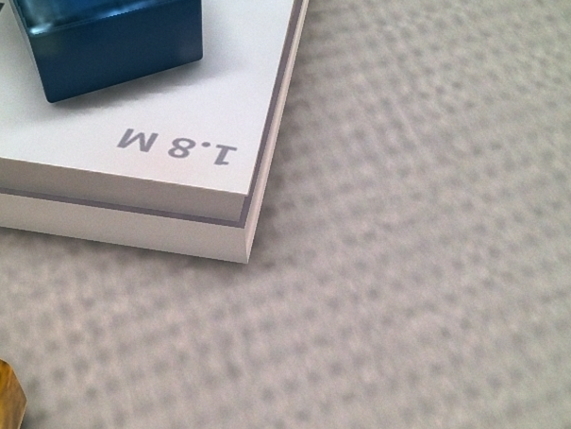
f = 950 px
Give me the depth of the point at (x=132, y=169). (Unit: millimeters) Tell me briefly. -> 315 mm.
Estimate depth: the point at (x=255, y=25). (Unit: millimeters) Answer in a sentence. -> I'd estimate 356 mm.
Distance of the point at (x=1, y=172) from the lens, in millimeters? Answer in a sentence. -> The depth is 327 mm.
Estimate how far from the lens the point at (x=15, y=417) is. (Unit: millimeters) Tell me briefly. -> 293 mm.
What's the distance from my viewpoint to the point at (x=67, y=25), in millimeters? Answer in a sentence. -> I'd say 307 mm.
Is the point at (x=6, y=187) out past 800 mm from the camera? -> Nope.
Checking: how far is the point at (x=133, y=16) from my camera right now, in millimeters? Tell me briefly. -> Looks like 313 mm.
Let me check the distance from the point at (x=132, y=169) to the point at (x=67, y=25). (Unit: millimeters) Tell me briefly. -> Best guess: 51 mm.
